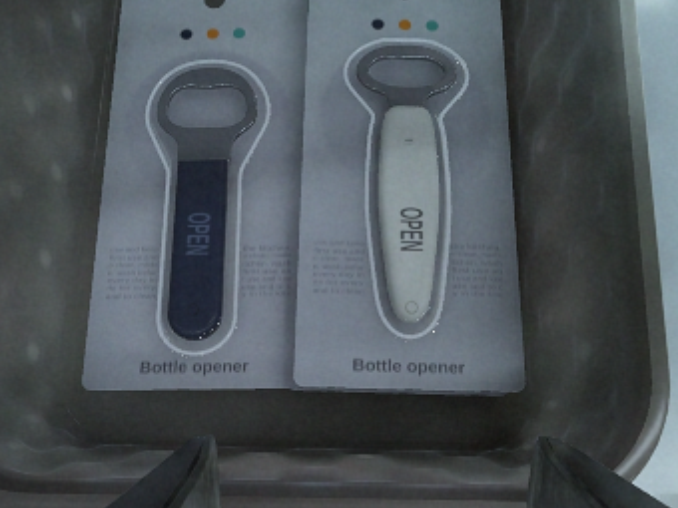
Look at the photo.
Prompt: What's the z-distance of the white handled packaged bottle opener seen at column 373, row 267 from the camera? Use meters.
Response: ~0.237 meters

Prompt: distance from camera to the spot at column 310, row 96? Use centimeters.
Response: ~26.1 centimeters

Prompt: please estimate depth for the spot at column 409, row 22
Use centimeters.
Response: ~27.3 centimeters

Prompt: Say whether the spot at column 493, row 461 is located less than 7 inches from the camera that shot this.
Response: No

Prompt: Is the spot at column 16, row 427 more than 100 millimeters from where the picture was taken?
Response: Yes

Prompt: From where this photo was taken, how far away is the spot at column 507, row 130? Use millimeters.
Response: ~259 millimeters

